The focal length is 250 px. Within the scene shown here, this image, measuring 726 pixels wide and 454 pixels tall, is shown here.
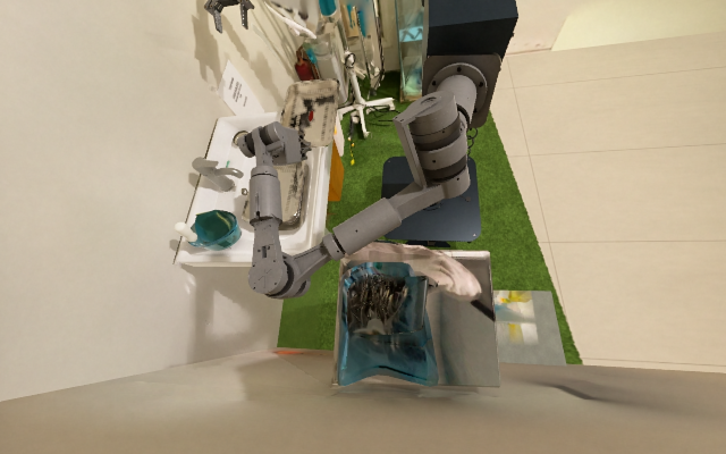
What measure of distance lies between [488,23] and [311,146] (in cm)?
54.5

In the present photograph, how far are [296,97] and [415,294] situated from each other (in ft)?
2.723

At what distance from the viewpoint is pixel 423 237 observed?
133.5 centimetres

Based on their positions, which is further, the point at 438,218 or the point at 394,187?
the point at 394,187

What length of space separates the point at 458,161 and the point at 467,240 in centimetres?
98.1

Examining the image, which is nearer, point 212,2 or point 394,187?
point 212,2

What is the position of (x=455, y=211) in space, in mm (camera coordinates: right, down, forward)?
(497, -82, 1357)

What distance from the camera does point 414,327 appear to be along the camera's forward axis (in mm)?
637

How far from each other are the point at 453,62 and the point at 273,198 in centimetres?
43.1

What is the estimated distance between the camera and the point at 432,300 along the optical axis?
706mm

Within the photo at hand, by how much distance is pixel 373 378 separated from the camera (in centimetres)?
66.9

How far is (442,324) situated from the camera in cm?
68.1

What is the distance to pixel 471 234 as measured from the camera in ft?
4.271

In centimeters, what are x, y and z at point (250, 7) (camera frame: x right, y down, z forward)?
(-34.9, -67.8, 78.0)

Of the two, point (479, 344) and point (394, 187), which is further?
point (394, 187)

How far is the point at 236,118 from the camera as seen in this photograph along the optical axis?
1024mm

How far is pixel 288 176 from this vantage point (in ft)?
3.340

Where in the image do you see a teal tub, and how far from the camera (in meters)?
[234,233], 0.835 meters

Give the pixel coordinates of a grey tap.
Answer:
(214, 175)
